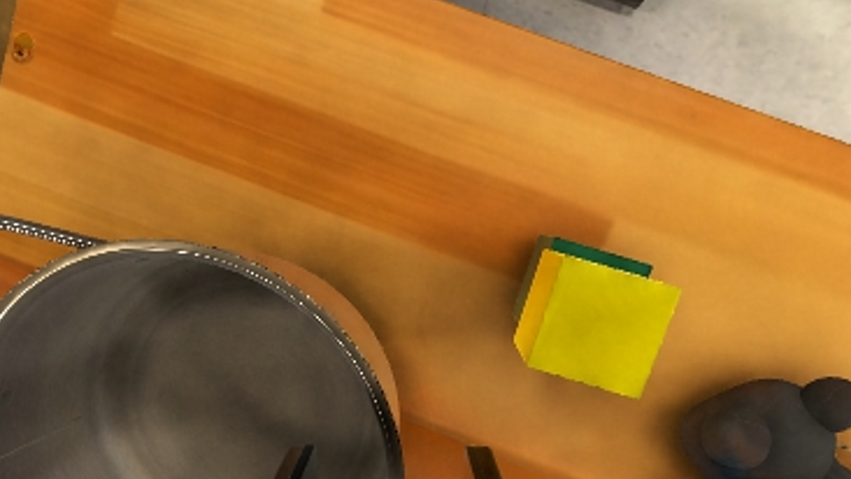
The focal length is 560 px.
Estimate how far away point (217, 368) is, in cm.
20.9
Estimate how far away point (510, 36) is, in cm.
18.1
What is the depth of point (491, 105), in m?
0.185
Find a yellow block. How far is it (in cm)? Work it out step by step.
Pixel: (573, 338)
Edges: (525, 303), (660, 344)
Apparent span = √((660 − 525)² + (344 − 303)²) = 141 px
True span ≈ 3.5 cm
Depth = focal length × true span / apparent span = 560 × 3.5 / 141 = 13.9 cm
